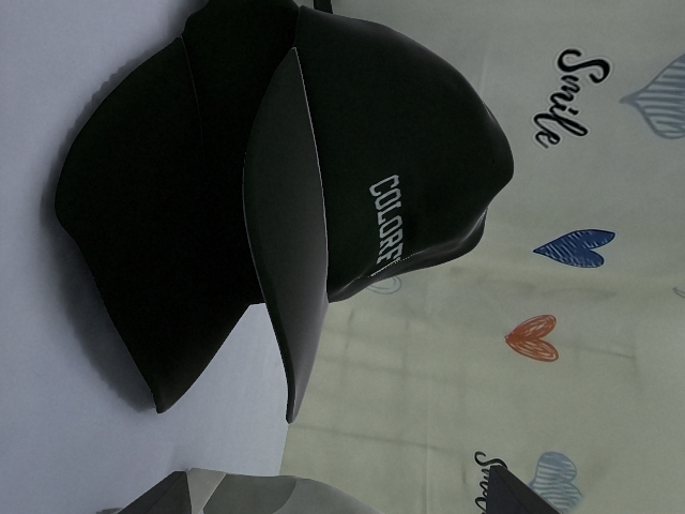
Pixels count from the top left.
the black cap at (366, 179) sideways correction: Right by 10 mm.
TCP to the black cap at (366, 179) along tool axis: 132 mm.
hand-frame displacement to point (67, 326): Left by 105 mm; up by 12 mm; forward by 62 mm.
point (422, 201) separation from fingertips: 168 mm.
end effector advance needed to reach point (116, 367): 85 mm.
point (116, 367) lateral side vs the fingertips: Left.
